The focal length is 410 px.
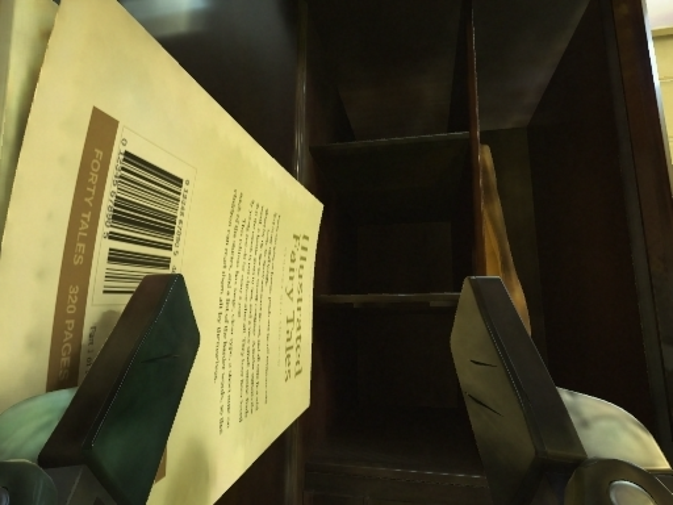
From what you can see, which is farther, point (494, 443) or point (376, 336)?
point (376, 336)

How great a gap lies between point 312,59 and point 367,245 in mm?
265

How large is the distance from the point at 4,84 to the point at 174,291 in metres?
0.044

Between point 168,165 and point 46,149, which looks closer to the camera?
point 46,149

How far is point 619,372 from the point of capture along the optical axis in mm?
305

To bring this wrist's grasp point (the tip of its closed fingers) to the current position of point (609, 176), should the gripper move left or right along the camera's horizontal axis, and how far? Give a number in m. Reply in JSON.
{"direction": "right", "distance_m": 0.210}

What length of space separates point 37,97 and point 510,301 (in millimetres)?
89

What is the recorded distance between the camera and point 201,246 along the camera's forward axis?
0.409 feet

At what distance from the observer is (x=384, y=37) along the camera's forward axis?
1.238ft

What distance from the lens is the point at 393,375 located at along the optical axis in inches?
20.34

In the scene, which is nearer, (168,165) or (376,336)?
(168,165)

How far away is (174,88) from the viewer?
0.100m

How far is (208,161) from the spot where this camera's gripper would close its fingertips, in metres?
0.060

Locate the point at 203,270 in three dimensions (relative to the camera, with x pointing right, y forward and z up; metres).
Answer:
(-0.041, 0.127, -0.006)

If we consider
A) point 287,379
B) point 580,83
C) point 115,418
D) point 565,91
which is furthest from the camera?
point 565,91

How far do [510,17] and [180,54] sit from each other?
0.310 m

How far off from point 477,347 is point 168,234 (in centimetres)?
8.1

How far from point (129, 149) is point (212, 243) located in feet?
0.153

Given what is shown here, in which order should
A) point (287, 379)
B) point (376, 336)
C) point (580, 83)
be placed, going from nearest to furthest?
1. point (287, 379)
2. point (580, 83)
3. point (376, 336)

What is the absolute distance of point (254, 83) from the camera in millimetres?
236

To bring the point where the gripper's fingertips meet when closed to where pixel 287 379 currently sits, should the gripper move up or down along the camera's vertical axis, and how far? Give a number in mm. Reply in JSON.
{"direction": "down", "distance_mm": 55}

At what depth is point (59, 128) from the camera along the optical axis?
7.2 cm

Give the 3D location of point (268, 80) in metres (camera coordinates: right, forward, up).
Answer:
(-0.043, 0.259, 0.109)

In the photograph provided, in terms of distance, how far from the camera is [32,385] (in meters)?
0.071

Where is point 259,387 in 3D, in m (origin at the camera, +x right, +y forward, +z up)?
(-0.033, 0.175, -0.058)

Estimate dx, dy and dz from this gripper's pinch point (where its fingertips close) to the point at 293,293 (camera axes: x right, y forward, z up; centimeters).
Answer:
(-2.1, 12.8, -1.2)

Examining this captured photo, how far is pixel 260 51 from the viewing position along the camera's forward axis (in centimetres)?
24.8
